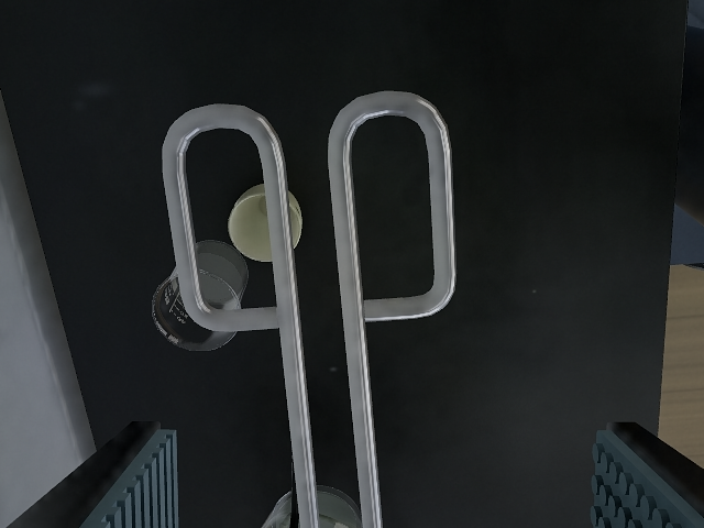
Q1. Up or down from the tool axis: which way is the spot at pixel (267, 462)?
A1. Down.

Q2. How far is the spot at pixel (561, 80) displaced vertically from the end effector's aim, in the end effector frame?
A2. 11.2 centimeters up.

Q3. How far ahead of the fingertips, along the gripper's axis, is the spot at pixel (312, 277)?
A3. 37.0 centimeters.

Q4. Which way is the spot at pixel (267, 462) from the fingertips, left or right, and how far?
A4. 6.6 centimeters left.

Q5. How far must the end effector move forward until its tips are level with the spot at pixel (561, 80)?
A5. 33.4 centimeters.

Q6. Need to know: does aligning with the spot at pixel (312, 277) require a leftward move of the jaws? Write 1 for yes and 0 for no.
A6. 1

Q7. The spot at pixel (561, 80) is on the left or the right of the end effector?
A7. Right.

